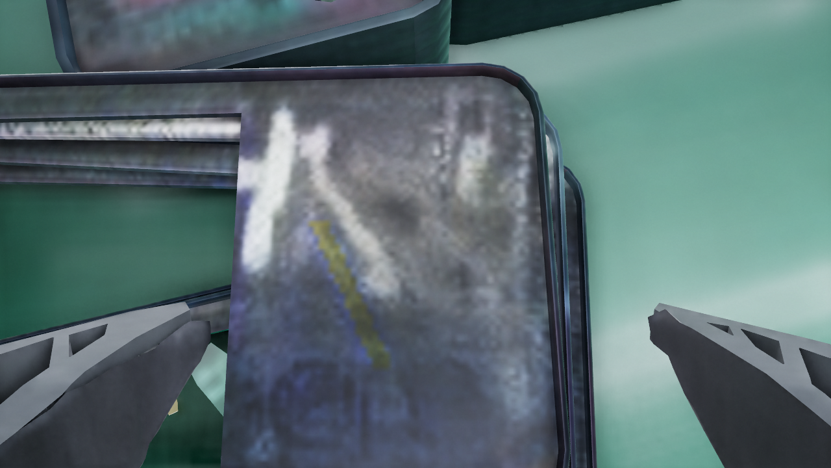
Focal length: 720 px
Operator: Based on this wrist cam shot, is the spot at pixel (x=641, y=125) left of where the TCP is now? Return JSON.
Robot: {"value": false}
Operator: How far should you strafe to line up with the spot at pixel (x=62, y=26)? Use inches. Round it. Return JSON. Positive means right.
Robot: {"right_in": -3}
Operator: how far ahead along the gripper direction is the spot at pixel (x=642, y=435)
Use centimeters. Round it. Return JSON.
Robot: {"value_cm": 3}
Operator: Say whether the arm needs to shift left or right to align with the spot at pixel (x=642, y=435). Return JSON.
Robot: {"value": "right"}
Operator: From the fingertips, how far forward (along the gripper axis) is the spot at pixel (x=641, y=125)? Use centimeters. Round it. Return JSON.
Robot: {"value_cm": 7}
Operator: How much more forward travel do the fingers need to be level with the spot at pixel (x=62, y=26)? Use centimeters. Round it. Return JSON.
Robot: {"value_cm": 3}
